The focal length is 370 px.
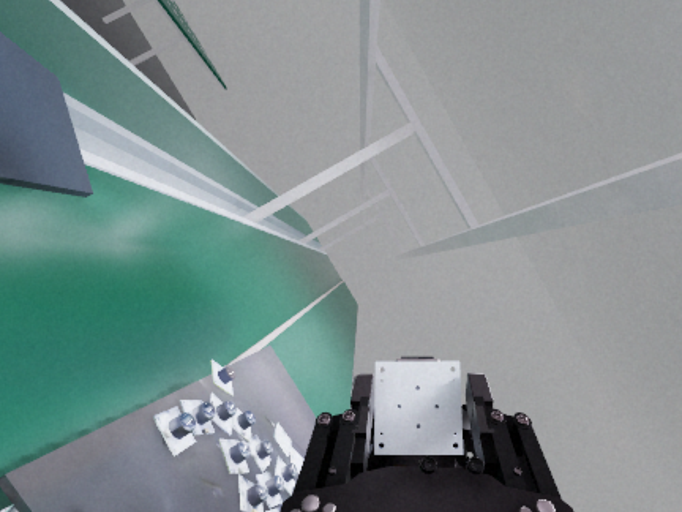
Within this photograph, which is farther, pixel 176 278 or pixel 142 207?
pixel 142 207

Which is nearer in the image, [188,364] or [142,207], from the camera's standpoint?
[188,364]

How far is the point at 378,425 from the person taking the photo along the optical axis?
0.17 meters

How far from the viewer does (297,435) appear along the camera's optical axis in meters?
0.67

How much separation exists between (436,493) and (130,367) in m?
0.48

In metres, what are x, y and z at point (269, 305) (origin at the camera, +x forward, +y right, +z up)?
(1.200, -0.200, -0.162)

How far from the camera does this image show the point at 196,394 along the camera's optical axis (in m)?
0.47

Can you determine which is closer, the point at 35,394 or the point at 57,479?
the point at 57,479

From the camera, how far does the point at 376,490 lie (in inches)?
4.57

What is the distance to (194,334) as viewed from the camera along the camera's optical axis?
0.69 metres

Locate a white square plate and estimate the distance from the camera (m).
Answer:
[411,411], 0.170 m

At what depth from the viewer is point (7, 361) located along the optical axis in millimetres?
372

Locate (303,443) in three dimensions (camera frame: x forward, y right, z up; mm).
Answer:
(674, -56, -340)

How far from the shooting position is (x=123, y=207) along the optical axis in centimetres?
73.7

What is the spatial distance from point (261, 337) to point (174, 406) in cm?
55.5

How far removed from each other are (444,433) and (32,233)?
0.53 m

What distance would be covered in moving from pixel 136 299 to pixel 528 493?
0.60 metres

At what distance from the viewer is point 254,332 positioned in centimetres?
95.1
